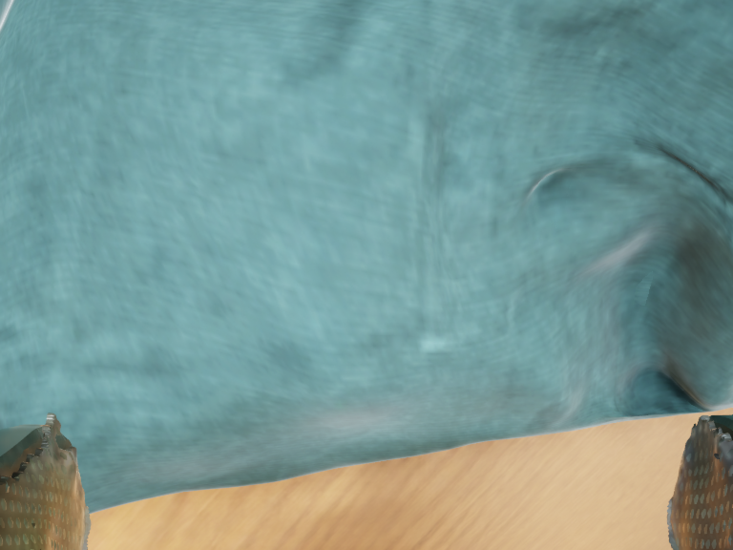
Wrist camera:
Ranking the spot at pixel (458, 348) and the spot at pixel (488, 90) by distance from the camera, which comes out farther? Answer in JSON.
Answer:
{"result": "spot at pixel (458, 348)"}
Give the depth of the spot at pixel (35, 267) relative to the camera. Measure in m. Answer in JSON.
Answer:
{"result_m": 0.14}
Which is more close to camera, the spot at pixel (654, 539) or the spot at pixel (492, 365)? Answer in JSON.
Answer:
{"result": "spot at pixel (492, 365)"}
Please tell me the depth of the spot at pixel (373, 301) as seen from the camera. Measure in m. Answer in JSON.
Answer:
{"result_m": 0.14}
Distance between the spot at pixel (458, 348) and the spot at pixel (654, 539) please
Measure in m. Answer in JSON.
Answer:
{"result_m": 0.14}
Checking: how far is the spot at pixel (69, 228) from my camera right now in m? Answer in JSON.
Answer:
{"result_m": 0.13}
